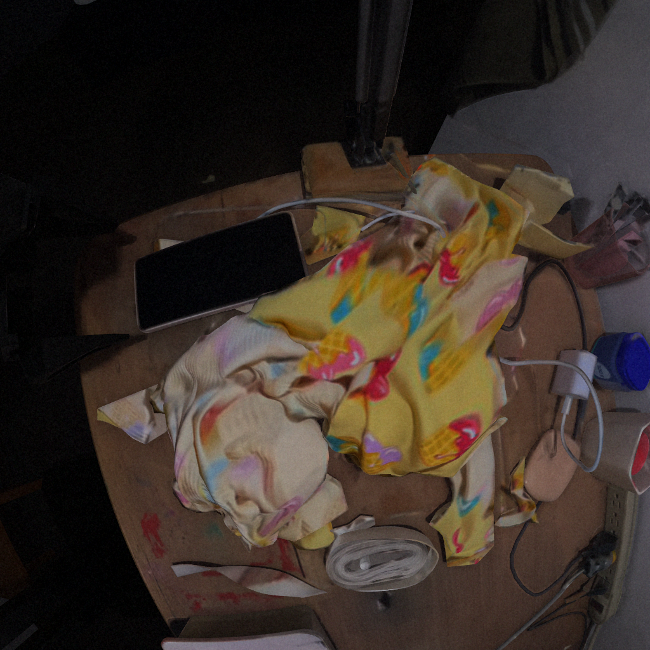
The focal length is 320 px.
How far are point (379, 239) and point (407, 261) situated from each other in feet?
0.102

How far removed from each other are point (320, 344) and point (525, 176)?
0.262 metres

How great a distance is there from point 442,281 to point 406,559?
258mm

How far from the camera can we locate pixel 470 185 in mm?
277

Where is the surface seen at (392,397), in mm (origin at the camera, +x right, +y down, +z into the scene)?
(50, 53, 230)

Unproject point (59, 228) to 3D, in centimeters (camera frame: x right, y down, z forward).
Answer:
(-21.9, -7.9, 19.7)

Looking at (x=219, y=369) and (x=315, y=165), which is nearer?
(x=219, y=369)

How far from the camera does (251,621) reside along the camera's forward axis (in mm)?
236

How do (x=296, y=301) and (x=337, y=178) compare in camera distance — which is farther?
(x=337, y=178)

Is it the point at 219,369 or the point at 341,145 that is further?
the point at 341,145

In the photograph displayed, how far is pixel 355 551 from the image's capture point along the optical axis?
0.802 ft

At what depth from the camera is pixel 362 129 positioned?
0.227 meters

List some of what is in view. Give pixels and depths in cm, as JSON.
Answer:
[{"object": "yellow fabric scrap", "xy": [452, 522], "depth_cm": 24.2}, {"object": "black phone", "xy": [221, 259], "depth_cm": 28.0}, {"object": "white elastic roll", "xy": [367, 570], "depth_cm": 24.2}]

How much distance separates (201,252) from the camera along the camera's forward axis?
28.2 cm

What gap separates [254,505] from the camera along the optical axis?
0.715 ft

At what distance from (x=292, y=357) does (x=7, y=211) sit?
20.4cm

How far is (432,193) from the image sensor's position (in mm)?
281

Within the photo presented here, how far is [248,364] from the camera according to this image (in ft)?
0.807
